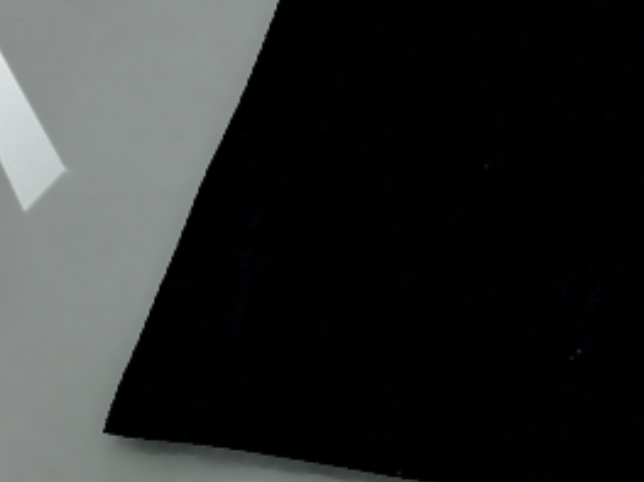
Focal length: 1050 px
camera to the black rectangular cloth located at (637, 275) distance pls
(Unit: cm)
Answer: 26.1
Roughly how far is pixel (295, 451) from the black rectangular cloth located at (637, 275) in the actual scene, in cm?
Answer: 10.8
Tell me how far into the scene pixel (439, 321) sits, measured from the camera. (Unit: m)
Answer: 0.292
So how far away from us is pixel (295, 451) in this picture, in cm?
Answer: 29.6
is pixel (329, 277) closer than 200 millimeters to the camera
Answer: no
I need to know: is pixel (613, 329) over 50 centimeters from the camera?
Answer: no
